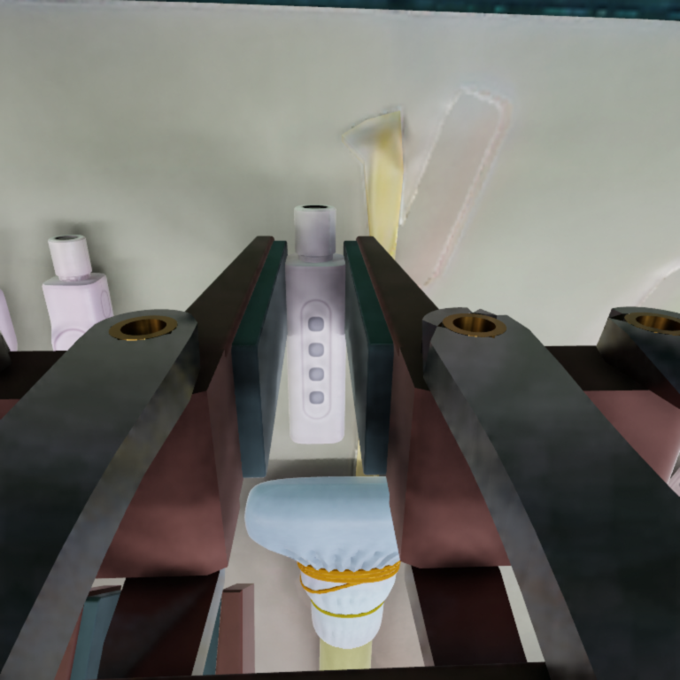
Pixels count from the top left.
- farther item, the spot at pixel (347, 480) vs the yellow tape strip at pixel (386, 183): The spot at pixel (347, 480).
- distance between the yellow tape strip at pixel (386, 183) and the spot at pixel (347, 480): 9.7 centimetres.
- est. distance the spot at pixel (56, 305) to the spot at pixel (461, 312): 11.9 centimetres.
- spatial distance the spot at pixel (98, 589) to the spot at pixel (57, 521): 10.6 centimetres.
